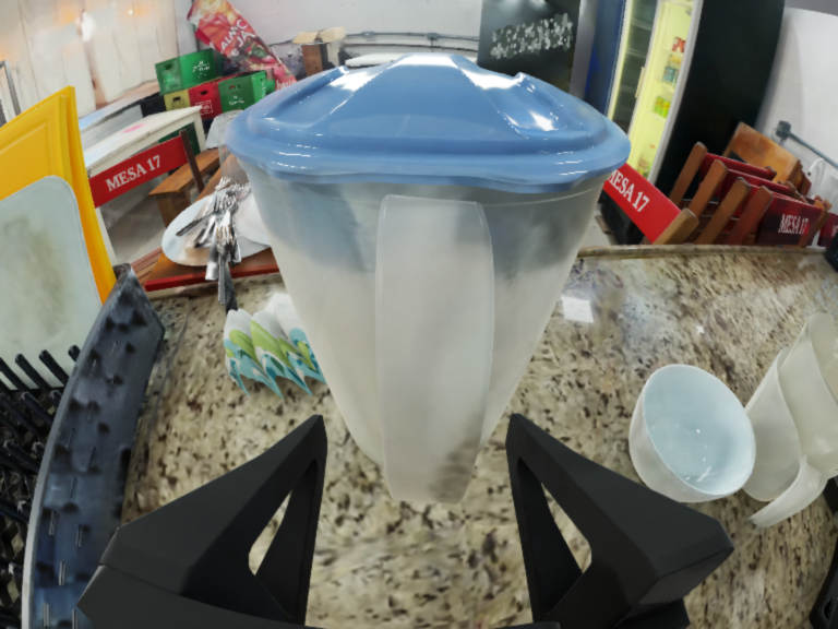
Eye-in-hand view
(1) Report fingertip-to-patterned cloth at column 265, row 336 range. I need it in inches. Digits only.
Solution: 9.8
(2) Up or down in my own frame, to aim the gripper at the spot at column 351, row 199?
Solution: up
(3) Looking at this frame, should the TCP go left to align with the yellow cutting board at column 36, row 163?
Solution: Yes
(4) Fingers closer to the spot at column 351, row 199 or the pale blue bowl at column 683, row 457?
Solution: spot at column 351, row 199
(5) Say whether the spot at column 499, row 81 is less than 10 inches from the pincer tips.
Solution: Yes
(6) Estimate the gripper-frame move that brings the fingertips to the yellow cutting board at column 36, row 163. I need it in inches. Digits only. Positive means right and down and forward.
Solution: [-14.6, -5.4, 6.0]
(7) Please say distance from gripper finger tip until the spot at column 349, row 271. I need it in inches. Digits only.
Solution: 2.2
